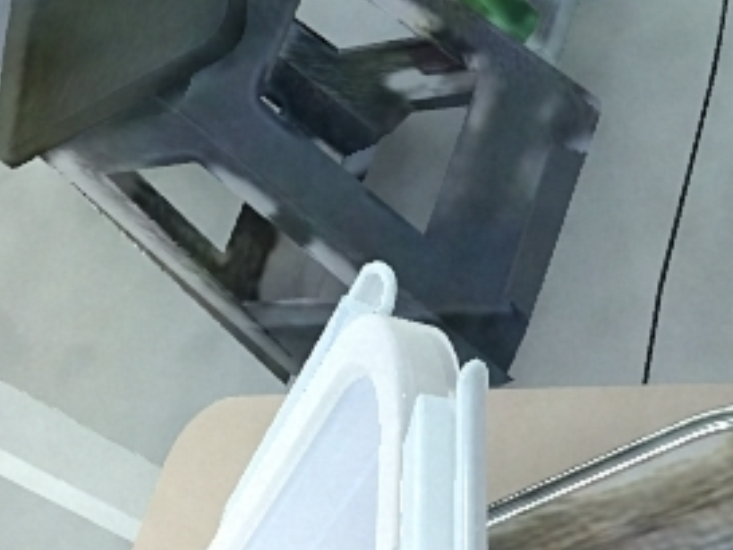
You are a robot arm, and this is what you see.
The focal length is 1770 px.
**What's the camera depth reading for the spot at column 167, row 363 (metres)? Round it.**
2.1

**What's the camera depth reading for the spot at column 680, row 87 (metres)? Round it.**
1.7

**What's the camera depth reading for the spot at column 108, row 100 (metres)? Round it.**
1.4

**What's the camera depth reading for the spot at column 452, row 46 (metres)? Round it.**
1.7

**What's the camera depth reading for the spot at column 65, row 500 (metres)? Round it.**
1.5

